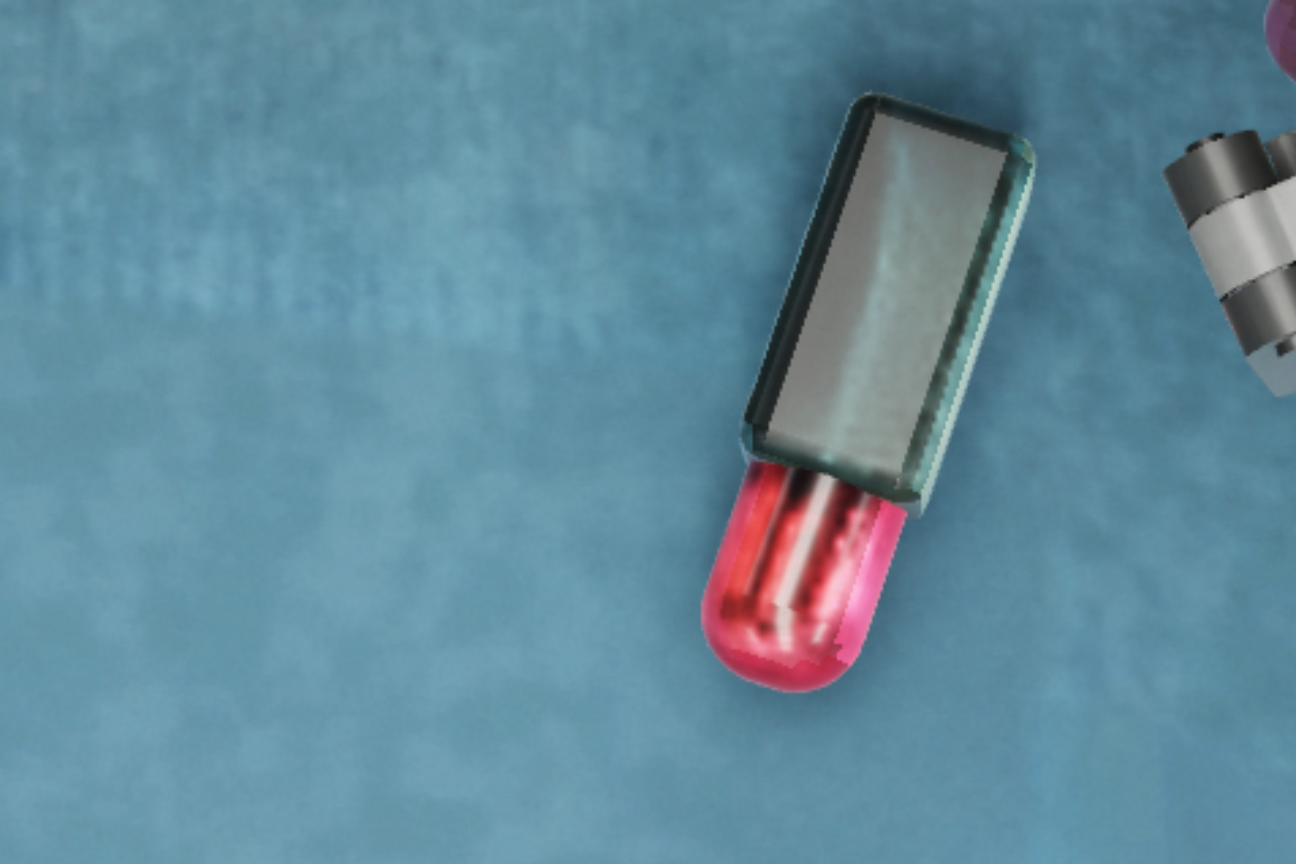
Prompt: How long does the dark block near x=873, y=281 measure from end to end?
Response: 0.109 meters

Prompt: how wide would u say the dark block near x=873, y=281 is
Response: 0.036 meters

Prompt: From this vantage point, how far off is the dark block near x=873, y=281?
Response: 0.568 meters

